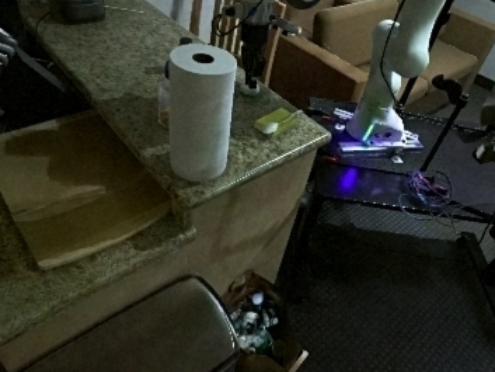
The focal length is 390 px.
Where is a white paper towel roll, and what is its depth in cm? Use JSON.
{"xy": [212, 87], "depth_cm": 74.6}
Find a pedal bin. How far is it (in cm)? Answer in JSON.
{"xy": [161, 347], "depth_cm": 92.4}
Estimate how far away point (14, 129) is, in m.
1.12
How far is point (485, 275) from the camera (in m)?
1.90
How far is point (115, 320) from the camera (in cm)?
95.7
